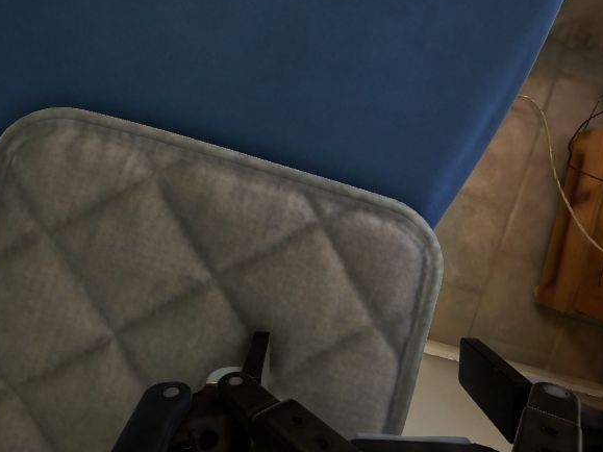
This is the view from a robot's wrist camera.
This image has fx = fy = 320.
- In three-dimensional space, how far apart are the point at 461,268 and the point at 380,41?
[A] 60.3 cm
[B] 114.5 cm
[C] 16.7 cm
[D] 31.7 cm
- B
- Depth estimate for the point at 380,41, please.
[A] 14.9 cm
[B] 29.0 cm
- A
- Compared to the point at 220,160, how much farther from the lens is the point at 559,162?
[A] 100.1 cm
[B] 21.1 cm
[C] 46.0 cm
- A
